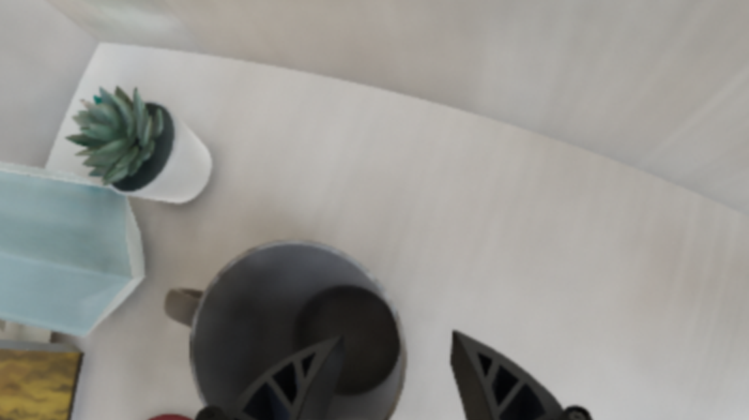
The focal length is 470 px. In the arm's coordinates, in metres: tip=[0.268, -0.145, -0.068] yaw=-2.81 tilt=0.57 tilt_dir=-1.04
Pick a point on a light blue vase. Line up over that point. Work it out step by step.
Light blue vase: pixel (85, 259)
Going straight down, the gripper lands at: (400, 344)
Offset right in the image ≈ -0.172 m
Offset up in the image ≈ 0.038 m
Image right, in the arm's axes = (cos(yaw), sin(yaw)) = (cos(-2.81), sin(-2.81)) = (-0.946, -0.326)
Image up, in the arm's axes = (-sin(yaw), cos(yaw)) = (0.326, -0.946)
Move = offset right × image right + offset up × image up = -0.172 × (-0.946, -0.326) + 0.038 × (0.326, -0.946) = (0.175, 0.020) m
New position = tip + move = (0.268, -0.145) + (0.175, 0.020) = (0.443, -0.125) m
Length of the move = √(0.175² + 0.020²) = 0.176 m
Lined up before moving (within 0.02 m)? 0.176 ≥ 0.02, so no
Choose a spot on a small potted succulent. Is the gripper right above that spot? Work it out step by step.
Small potted succulent: pixel (137, 165)
Going straight down, the gripper lands at: (400, 344)
Offset right in the image ≈ -0.146 m
Offset up in the image ≈ 0.091 m
Image right, in the arm's axes = (cos(yaw), sin(yaw)) = (cos(-2.81), sin(-2.81)) = (-0.946, -0.326)
Image up, in the arm's axes = (-sin(yaw), cos(yaw)) = (0.326, -0.946)
Move = offset right × image right + offset up × image up = -0.146 × (-0.946, -0.326) + 0.091 × (0.326, -0.946) = (0.168, -0.038) m
New position = tip + move = (0.268, -0.145) + (0.168, -0.038) = (0.436, -0.183) m
Length of the move = √(0.168² + (-0.038)²) = 0.172 m
Lined up (within 0.02 m)? 0.172 ≥ 0.02, so no
